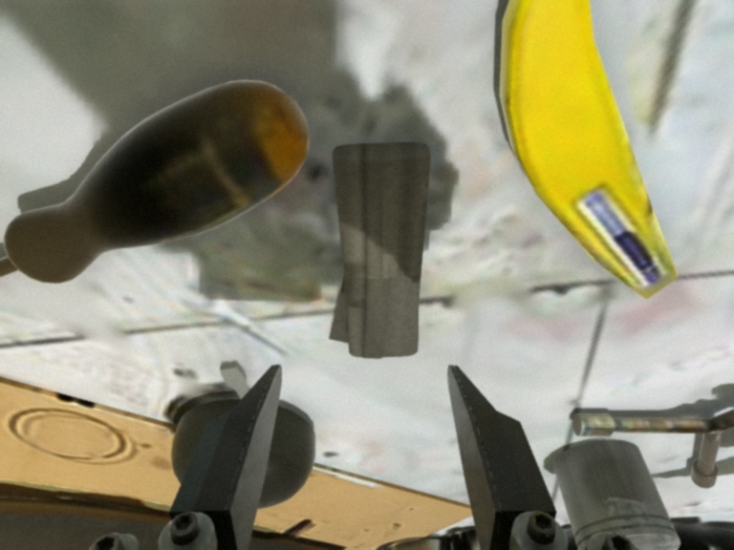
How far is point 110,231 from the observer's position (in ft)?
0.468

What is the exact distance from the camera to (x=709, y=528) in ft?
1.315

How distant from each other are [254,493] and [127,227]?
82mm

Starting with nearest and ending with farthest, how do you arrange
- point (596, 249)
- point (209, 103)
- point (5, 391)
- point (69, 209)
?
1. point (209, 103)
2. point (69, 209)
3. point (596, 249)
4. point (5, 391)

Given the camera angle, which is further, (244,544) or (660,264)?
(660,264)

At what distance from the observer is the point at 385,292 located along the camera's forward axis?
0.186 m

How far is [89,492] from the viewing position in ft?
1.090

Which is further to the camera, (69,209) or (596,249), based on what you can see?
(596,249)

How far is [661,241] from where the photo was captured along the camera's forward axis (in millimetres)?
168

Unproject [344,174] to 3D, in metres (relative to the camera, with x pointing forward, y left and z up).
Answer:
(0.150, 0.007, 0.032)

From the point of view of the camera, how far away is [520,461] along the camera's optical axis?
10.9 centimetres

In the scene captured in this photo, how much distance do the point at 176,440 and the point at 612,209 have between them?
230 millimetres

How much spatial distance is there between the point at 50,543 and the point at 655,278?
413 millimetres

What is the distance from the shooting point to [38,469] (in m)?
0.307

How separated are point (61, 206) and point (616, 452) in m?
0.310

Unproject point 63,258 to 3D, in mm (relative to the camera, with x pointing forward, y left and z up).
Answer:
(156, 99, 5)

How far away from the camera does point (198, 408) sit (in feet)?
0.831

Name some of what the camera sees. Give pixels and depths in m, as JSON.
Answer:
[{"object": "yellow utility knife", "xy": [556, 152], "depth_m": 0.143}, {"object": "dark grey block", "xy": [392, 240], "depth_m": 0.168}]
